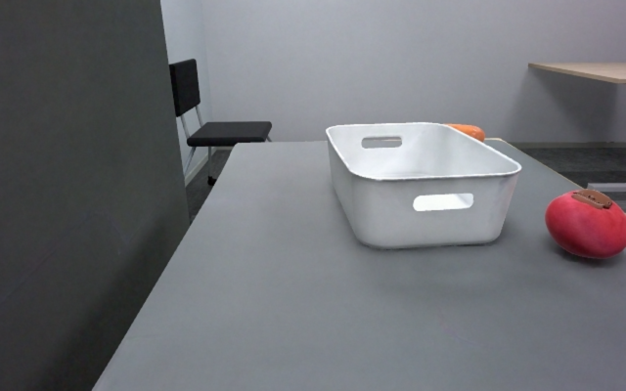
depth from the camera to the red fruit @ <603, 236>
About 447 millimetres
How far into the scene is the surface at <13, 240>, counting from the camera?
About 478 millimetres
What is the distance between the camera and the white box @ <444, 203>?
About 630 millimetres
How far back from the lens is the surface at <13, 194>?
About 479 millimetres
